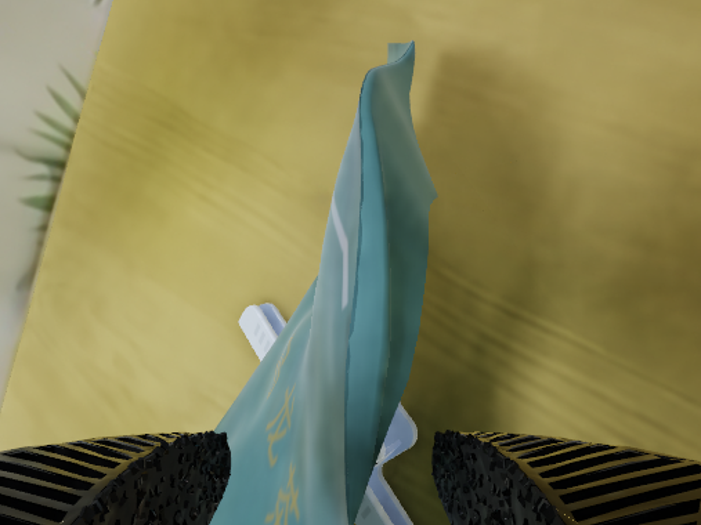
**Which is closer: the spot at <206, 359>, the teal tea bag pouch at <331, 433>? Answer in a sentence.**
The nearer one is the teal tea bag pouch at <331, 433>.

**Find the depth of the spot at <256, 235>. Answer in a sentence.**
I'd say 320 mm.

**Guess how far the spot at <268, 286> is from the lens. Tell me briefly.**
About 312 mm from the camera.

